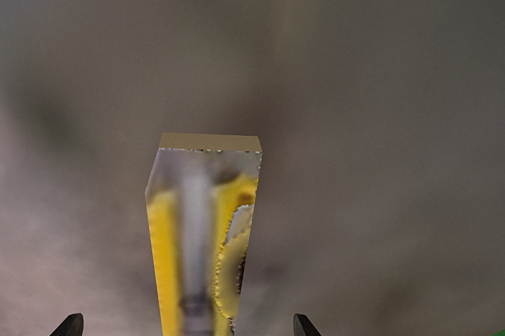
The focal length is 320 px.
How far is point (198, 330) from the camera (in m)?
0.147
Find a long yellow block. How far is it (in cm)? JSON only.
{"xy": [213, 249], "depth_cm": 12.1}
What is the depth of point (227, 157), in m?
0.101
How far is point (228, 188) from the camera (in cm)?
10.7
